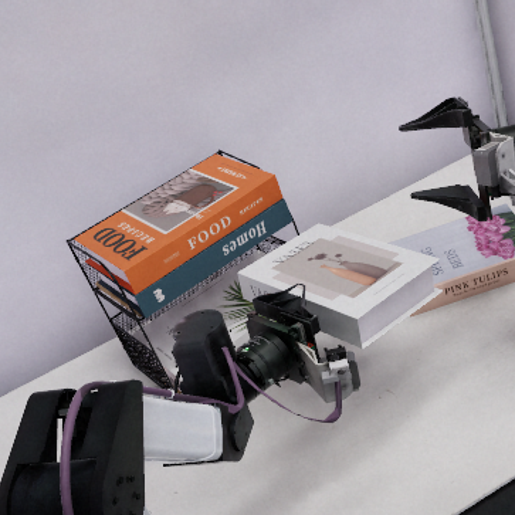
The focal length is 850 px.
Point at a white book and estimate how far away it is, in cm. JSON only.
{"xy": [383, 285], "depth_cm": 104.0}
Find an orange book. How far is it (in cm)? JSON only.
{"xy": [190, 212], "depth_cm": 125.0}
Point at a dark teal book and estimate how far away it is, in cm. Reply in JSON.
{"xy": [213, 256], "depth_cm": 123.9}
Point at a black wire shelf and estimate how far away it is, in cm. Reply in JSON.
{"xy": [139, 359], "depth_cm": 136.6}
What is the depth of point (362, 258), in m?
1.11
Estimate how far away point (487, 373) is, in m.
1.17
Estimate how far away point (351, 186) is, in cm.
164.8
